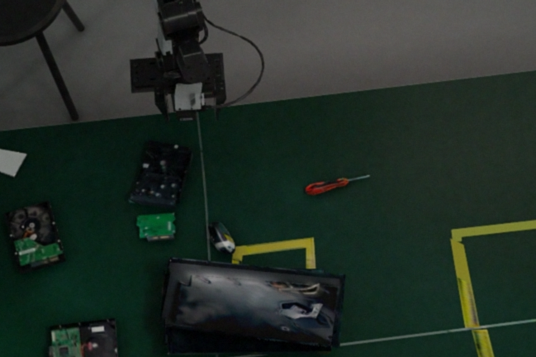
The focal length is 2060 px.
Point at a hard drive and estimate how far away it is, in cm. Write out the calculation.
Position in the image: (24, 225)
Opposite edges: (12, 243), (57, 230)
Span in the image = sqrt((57 - 12)^2 + (243 - 230)^2) = 47 px
Real span: about 10.1 cm
Depth = focal length * real span / span in the image = 2060 * 10.1 / 47 = 442.7 cm
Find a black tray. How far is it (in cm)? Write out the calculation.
Position in the image: (206, 307)
Opposite edges: (161, 292), (342, 311)
Span in the image = sqrt((342 - 161)^2 + (311 - 292)^2) = 182 px
Real span: about 38.5 cm
Depth = focal length * real span / span in the image = 2060 * 38.5 / 182 = 435.8 cm
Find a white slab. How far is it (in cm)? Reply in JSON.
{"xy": [13, 159], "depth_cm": 455.9}
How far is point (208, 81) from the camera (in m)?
4.189
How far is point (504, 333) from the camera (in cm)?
440.1
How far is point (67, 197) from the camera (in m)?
4.530
